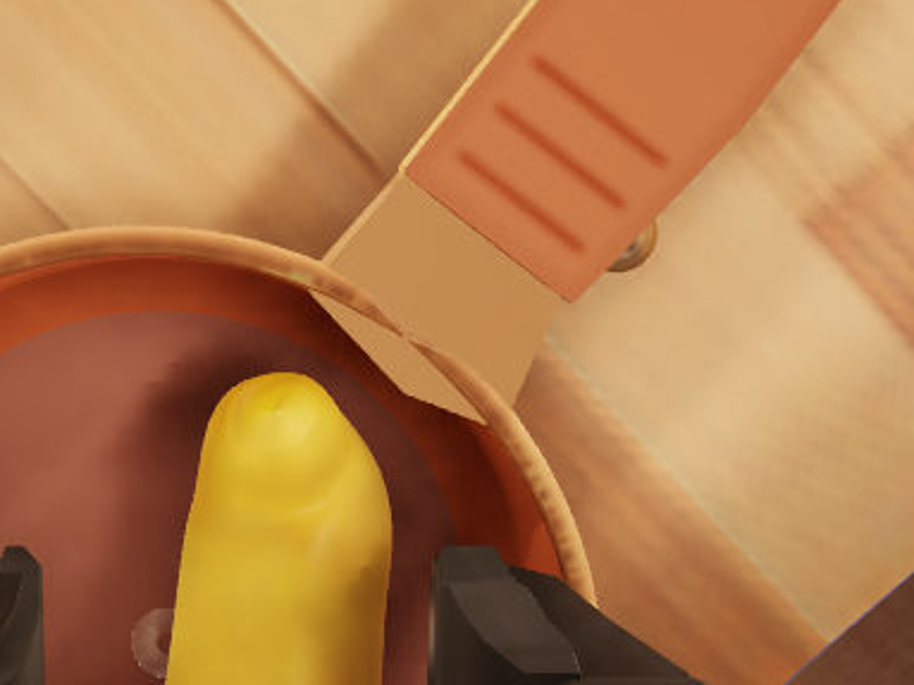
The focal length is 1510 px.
Prompt: What distance is the point at (884, 199) from the robot's fingertips, in centimeters? Format: JSON
Response: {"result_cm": 8.8}

